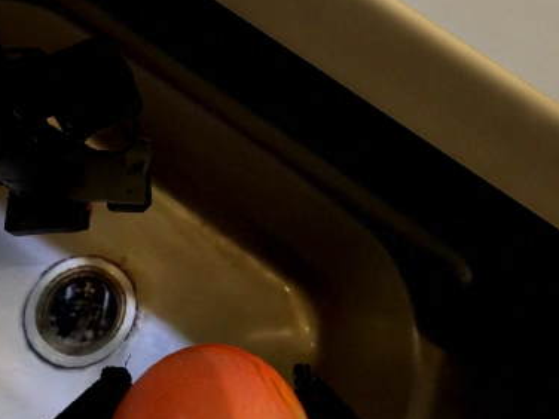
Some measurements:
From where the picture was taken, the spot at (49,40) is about 35.1 cm away.
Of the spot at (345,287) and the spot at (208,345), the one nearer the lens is the spot at (208,345).
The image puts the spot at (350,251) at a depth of 39.6 cm.
